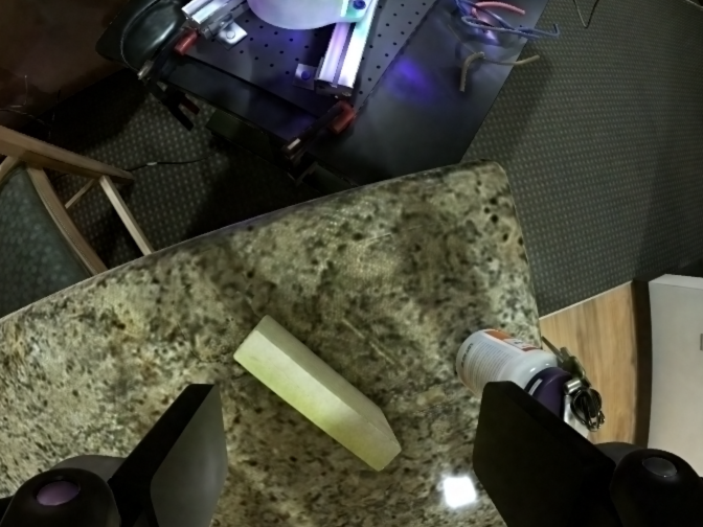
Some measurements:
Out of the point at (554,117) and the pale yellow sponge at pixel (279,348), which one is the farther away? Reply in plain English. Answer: Probably the point at (554,117).
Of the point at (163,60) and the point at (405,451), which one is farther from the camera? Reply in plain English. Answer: The point at (163,60), it's more distant.
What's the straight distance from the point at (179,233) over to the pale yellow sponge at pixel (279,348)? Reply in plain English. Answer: Roughly 1129 mm.
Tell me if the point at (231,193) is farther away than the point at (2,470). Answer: yep
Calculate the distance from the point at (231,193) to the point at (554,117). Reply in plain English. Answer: Just about 1280 mm.
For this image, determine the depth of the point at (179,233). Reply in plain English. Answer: Depth: 1181 mm.
